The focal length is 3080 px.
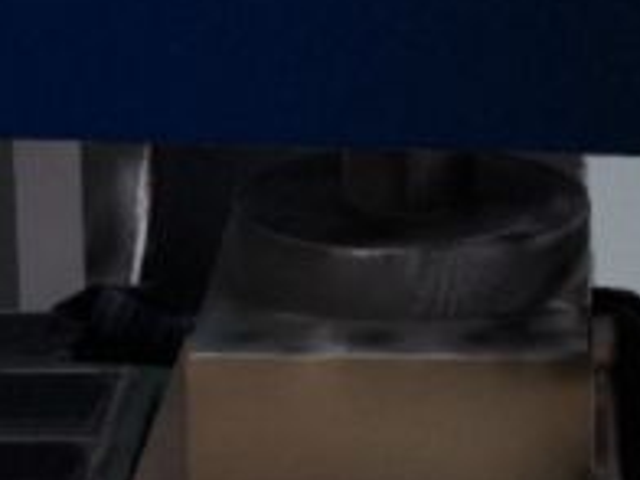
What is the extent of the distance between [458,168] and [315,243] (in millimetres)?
37

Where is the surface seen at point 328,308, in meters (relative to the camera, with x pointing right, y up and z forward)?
(0.002, -0.013, 0.602)

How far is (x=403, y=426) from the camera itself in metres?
0.585

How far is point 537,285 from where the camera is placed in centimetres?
60.5

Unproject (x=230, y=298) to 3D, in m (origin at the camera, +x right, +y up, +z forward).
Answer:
(-0.018, -0.012, 0.613)

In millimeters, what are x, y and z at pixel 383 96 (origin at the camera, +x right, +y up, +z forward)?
(11, 26, 548)

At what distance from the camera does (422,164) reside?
2.008ft

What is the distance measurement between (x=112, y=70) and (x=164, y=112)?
0.012 meters

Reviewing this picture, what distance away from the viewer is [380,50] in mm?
545

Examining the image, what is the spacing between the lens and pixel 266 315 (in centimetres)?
60.3

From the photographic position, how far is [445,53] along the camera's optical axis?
545mm

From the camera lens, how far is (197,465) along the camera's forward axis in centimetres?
59.0

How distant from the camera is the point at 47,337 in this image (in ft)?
5.217

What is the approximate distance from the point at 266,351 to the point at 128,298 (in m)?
0.141

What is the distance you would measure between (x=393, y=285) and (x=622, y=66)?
77 millimetres

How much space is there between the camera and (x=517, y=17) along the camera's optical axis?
541 millimetres
